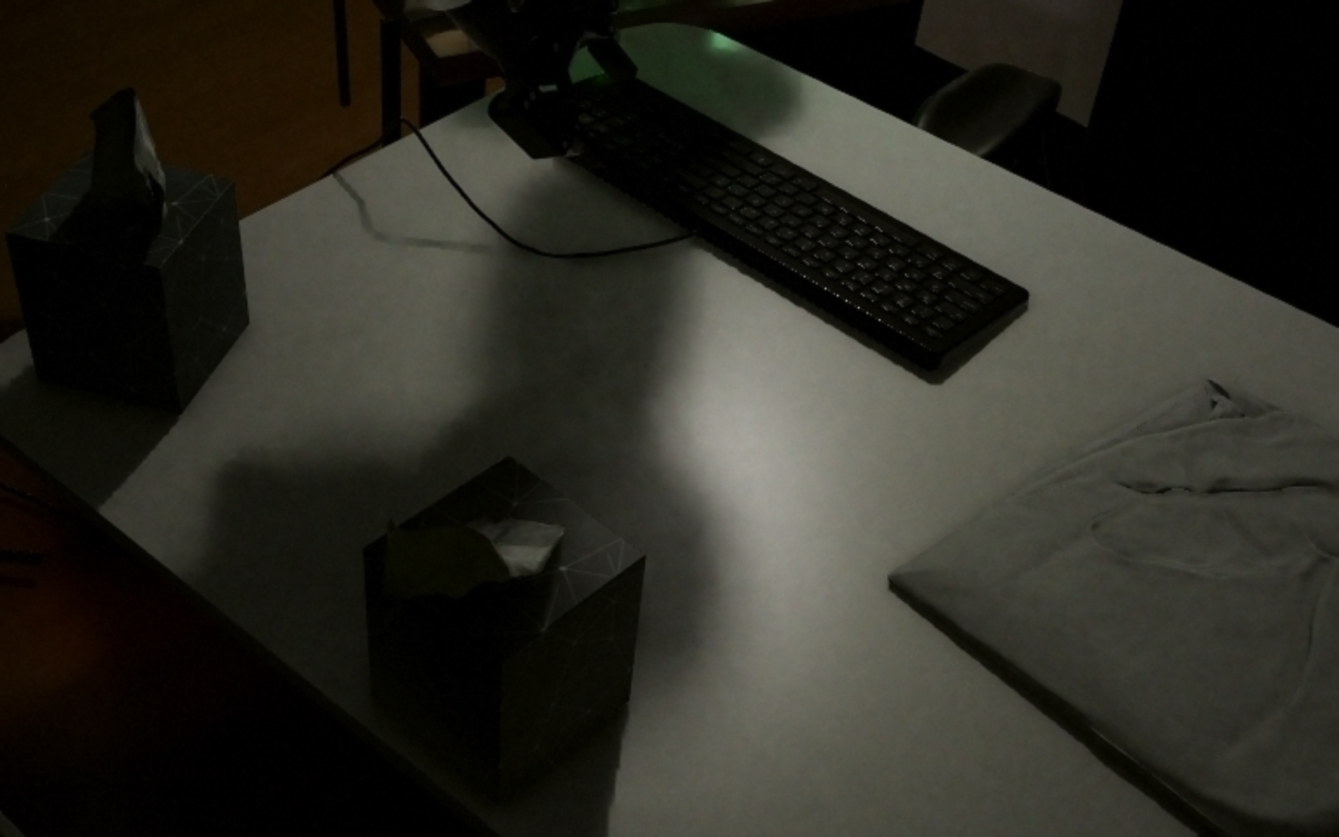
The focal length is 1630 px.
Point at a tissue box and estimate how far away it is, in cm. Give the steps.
Position in the image: (189, 285)
Edges: (8, 252), (247, 306)
Size in pixels = sqrt((247 - 8)^2 + (306 - 252)^2) = 245 px
True size: about 16.9 cm
Depth = focal length * true size / size in pixels = 1630 * 16.9 / 245 = 112.4 cm
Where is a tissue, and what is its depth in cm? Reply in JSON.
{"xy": [499, 553], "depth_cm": 75.8}
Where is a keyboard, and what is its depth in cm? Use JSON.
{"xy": [883, 283], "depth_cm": 125.8}
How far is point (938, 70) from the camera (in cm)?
254.4
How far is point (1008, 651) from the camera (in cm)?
99.5
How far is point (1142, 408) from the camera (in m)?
1.200
